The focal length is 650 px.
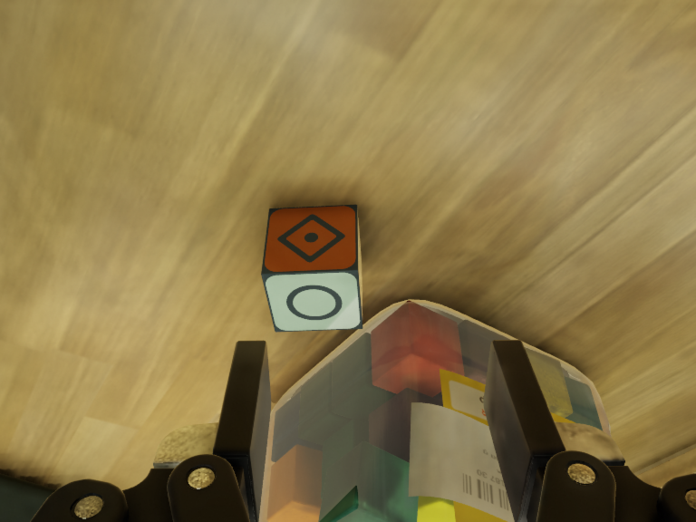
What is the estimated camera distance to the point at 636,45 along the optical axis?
0.173 metres

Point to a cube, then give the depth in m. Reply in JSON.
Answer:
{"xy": [299, 272], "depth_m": 0.194}

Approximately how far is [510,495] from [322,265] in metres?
0.086

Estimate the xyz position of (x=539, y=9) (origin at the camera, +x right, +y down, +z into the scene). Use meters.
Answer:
(0.048, -0.064, 0.166)

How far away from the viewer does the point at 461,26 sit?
0.169 meters

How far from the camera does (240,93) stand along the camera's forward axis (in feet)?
0.602

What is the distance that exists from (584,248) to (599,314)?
4.1 cm

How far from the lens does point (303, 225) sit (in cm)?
20.8

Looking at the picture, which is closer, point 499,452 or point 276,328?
point 499,452

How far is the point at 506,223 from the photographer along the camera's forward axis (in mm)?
221

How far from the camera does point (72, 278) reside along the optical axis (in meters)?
0.242

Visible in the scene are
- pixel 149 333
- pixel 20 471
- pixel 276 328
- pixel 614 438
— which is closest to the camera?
pixel 276 328

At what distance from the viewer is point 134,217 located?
0.218m

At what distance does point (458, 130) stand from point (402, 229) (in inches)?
1.70

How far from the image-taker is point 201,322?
0.261 meters

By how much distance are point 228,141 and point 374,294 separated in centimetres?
8.5

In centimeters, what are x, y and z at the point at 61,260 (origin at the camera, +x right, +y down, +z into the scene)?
(-10.3, 0.0, 23.4)

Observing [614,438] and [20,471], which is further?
[20,471]
